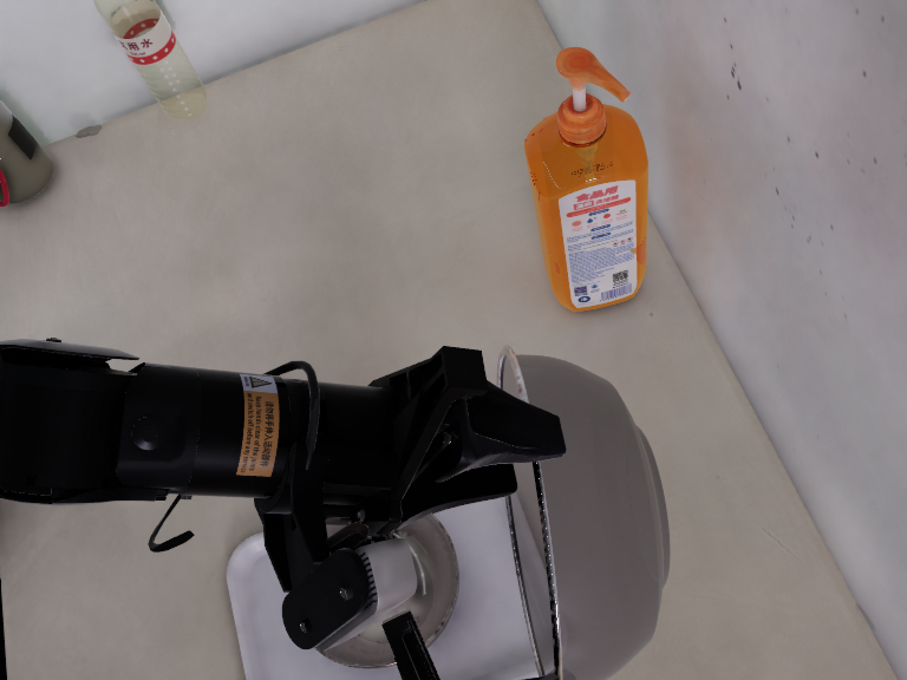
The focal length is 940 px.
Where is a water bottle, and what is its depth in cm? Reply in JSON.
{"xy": [129, 21], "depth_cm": 95.7}
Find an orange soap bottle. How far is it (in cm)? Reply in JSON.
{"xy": [593, 261], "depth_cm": 81.7}
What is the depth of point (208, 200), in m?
1.037
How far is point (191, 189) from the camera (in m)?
1.048
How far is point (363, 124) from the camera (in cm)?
104.9
